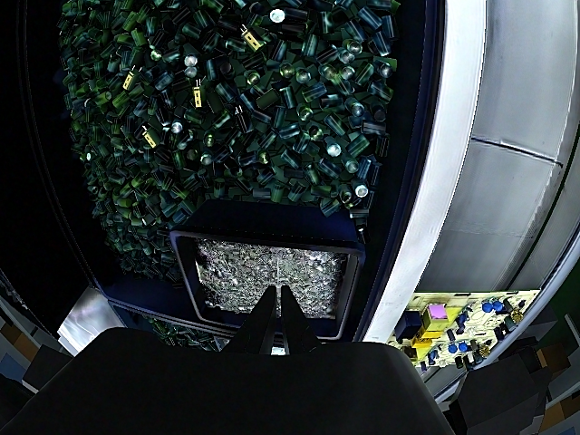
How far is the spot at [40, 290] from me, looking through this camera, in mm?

149 mm, roughly.

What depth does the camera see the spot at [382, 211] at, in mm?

151 mm.

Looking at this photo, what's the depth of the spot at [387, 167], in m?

I'd estimate 0.145 m.

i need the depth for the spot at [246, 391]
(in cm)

Around 1.9 cm.

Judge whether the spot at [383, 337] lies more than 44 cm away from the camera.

no

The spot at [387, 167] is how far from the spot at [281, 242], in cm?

Roughly 7.8 cm in a straight line.

